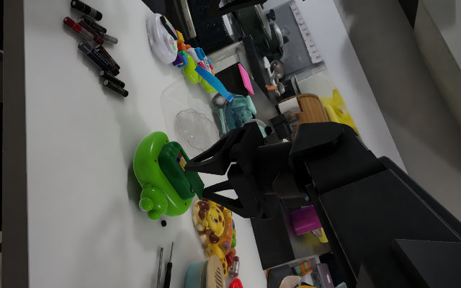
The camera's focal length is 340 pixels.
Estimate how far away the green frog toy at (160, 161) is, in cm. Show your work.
Actual span ≈ 12.4 cm
Opposite edges: (156, 131), (169, 216)
Apparent span = √((169 - 156)² + (216 - 131)²) = 86 px
Distance = focal length · actual span / apparent span = 340 · 12.4 / 86 = 49.0 cm
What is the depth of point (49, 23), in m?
0.419
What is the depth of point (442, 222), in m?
0.200
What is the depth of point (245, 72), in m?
0.993
